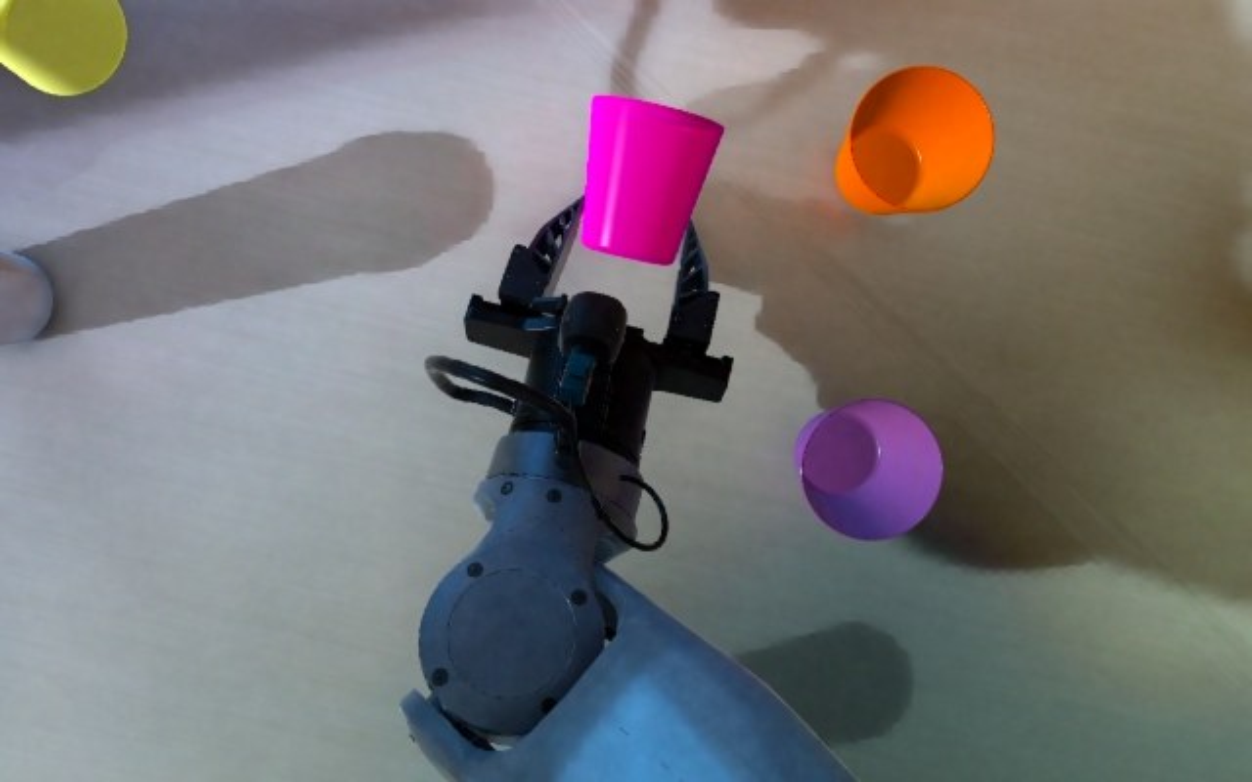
Question: For my lab report, what is the width of the pink plastic cup at <642, 139>?
Answer: 6.3 cm

Question: When you look at this picture and think about how far things are from the camera, which would you say is nearer, the pink plastic cup at <642, 139> or the purple plastic cup at <891, 462>?
Answer: the pink plastic cup

Question: Not the length, the width: how wide is the orange plastic cup at <930, 165>?
Answer: 8.0 cm

Question: From this vantage point, how far off is the orange plastic cup at <930, 165>?
Answer: 54.3 cm

